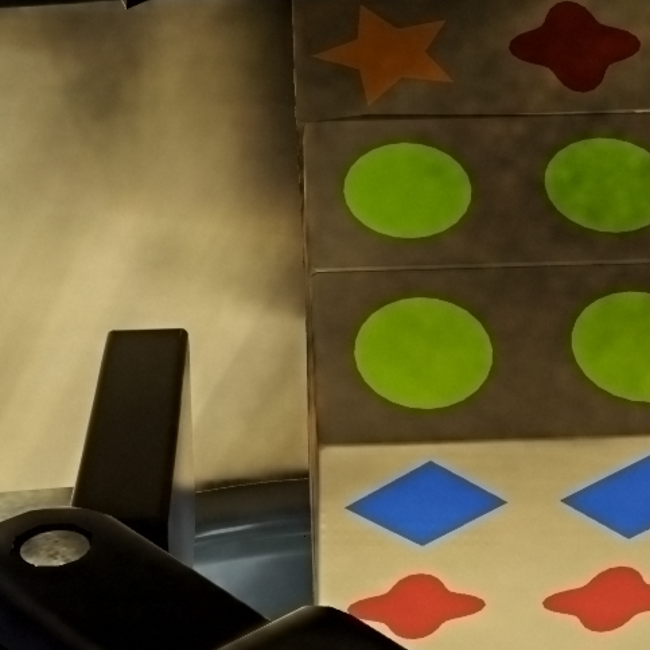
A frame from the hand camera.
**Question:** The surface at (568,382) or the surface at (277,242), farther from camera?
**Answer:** That's the surface at (277,242).

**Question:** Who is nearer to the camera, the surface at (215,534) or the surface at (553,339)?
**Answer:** The surface at (553,339) is closest.

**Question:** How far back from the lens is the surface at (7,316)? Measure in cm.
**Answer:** Somewhere near 19.6 cm.

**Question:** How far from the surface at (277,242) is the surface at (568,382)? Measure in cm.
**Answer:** About 6.8 cm apart.

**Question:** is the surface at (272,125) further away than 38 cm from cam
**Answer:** No.

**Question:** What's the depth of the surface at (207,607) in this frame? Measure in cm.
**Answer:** Roughly 10.4 cm from the viewpoint.

